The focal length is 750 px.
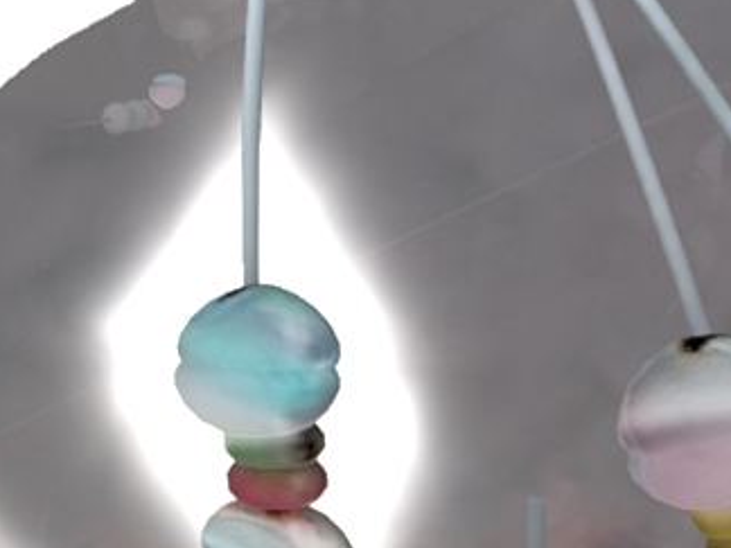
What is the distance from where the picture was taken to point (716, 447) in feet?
0.30

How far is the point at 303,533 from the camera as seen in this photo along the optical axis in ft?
0.39

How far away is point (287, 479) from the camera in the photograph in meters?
0.12

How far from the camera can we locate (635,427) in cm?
10.1

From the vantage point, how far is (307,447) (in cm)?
12.3

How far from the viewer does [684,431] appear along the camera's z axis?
0.307 feet

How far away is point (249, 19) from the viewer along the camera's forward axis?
11.5 centimetres
